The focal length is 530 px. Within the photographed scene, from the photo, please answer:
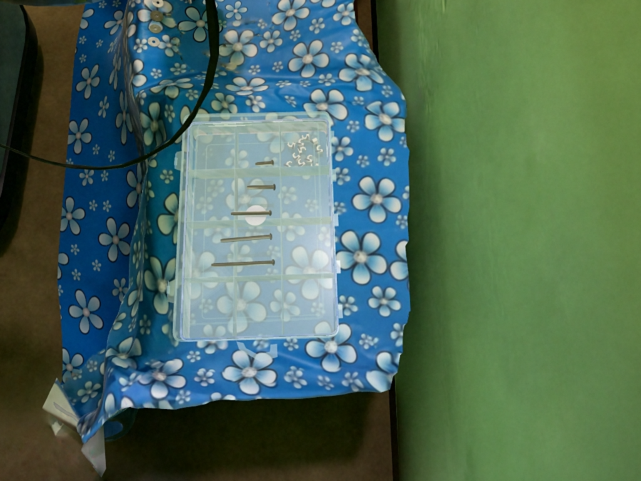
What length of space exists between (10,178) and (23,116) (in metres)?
0.120

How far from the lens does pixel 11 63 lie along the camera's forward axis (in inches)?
35.28

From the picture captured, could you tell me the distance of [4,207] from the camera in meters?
0.883

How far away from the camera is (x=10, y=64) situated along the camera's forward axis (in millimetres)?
892

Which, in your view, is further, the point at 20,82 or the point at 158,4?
the point at 20,82

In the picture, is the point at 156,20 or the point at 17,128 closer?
the point at 156,20

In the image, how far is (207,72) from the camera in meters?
0.480

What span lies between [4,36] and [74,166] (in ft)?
1.425

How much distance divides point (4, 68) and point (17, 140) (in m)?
0.119

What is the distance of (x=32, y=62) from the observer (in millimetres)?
967

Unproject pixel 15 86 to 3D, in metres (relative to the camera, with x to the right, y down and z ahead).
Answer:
(-0.524, -0.265, 0.913)

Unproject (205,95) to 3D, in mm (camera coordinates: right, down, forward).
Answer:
(-107, -135, 496)

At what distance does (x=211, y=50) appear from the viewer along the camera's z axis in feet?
1.530

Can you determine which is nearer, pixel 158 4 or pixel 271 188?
pixel 271 188

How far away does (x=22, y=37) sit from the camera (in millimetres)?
932

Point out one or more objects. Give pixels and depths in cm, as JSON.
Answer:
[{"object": "clear plastic compartment box", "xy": [291, 283], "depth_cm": 63.5}]

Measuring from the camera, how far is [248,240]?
0.646 metres

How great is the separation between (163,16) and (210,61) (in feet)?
1.378
